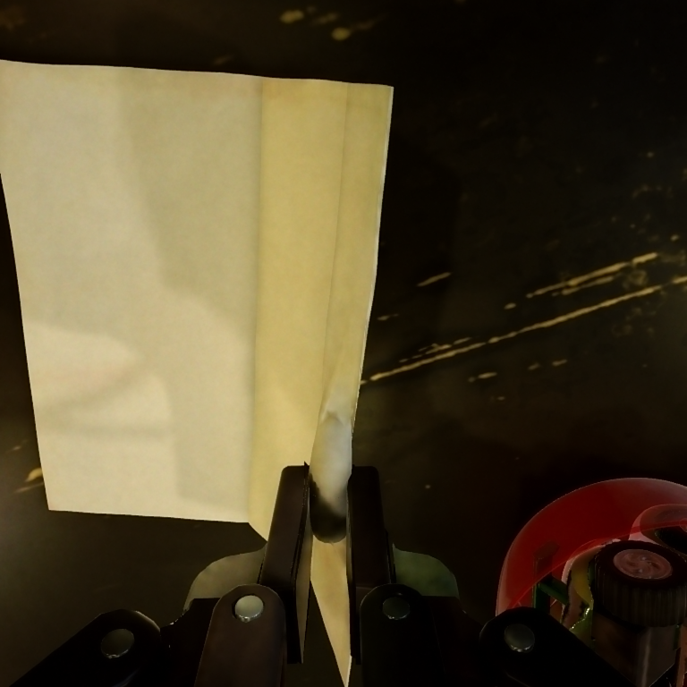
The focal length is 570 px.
Query: Pick the farther one: the surface at [587, 281] or the surface at [385, 683]. Return JSON.
Result: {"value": "surface at [587, 281]"}
Query: What's the z-distance of the surface at [648, 270] from the camera in mm? Return JSON.
Result: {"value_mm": 198}
Query: i need the depth for the surface at [614, 120]
Measure in mm. Return JSON.
Result: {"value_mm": 180}
Query: Would you say the surface at [143, 265] or the surface at [446, 469] is farther from the camera? Return JSON.
Result: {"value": "surface at [446, 469]"}
